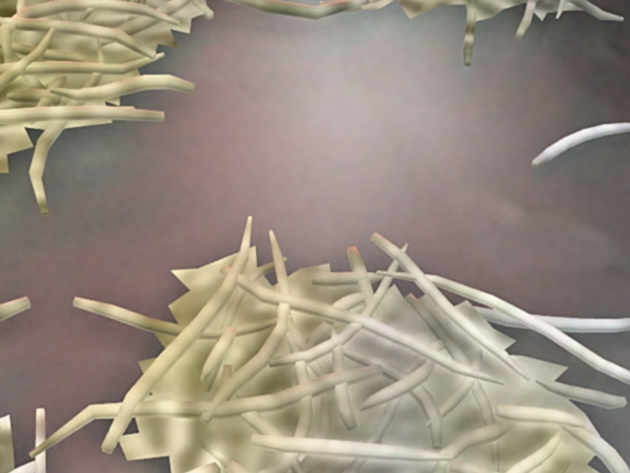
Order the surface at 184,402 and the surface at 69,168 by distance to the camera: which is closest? surface at 184,402
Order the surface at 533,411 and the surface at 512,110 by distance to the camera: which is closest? surface at 533,411
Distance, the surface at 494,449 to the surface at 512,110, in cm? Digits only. 11.6
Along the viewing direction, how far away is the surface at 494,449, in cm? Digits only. 20.6
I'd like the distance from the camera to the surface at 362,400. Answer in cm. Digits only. 21.1
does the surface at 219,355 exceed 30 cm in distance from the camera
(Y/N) N
